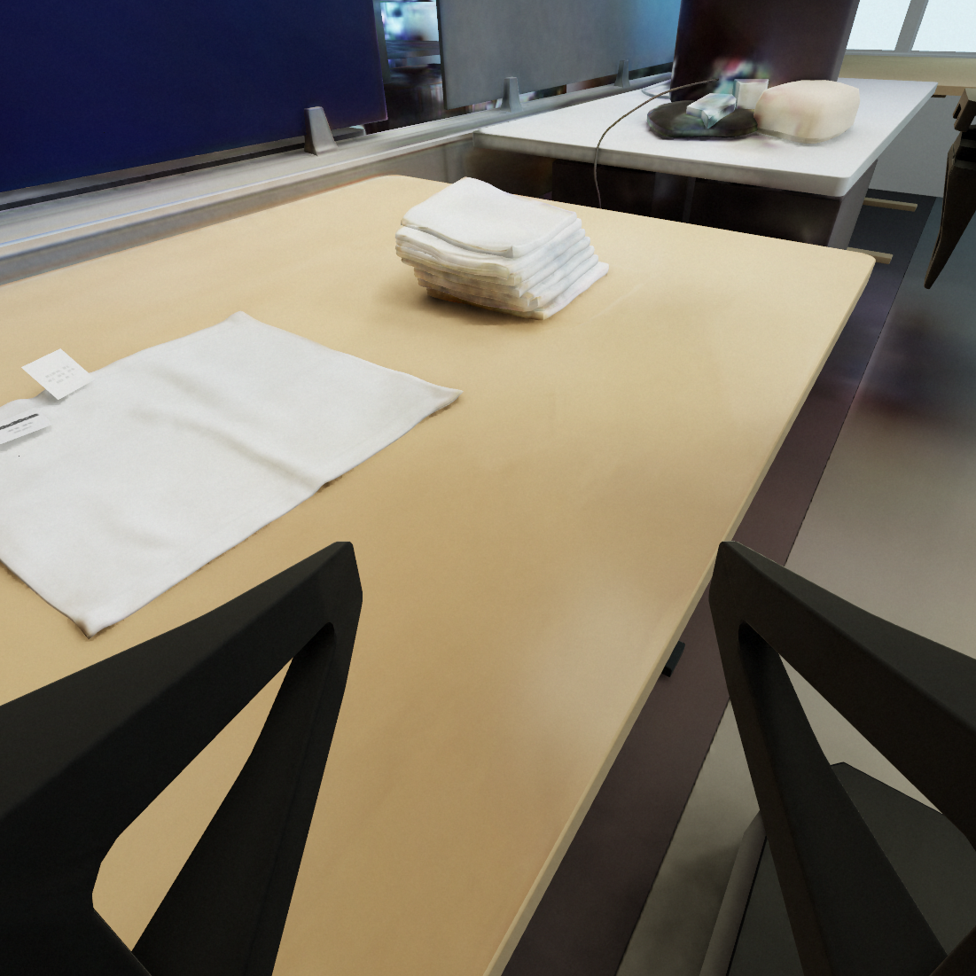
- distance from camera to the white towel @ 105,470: 40.5 centimetres
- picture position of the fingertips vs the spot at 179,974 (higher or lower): higher
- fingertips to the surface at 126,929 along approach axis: 1.1 centimetres
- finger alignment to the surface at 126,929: 15.0 centimetres to the left and 18.2 centimetres down
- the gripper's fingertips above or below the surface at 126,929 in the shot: above
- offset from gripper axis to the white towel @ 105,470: 31.2 centimetres to the left and 13.7 centimetres down
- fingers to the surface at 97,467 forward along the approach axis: 27.2 centimetres
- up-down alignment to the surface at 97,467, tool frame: 13.6 centimetres down
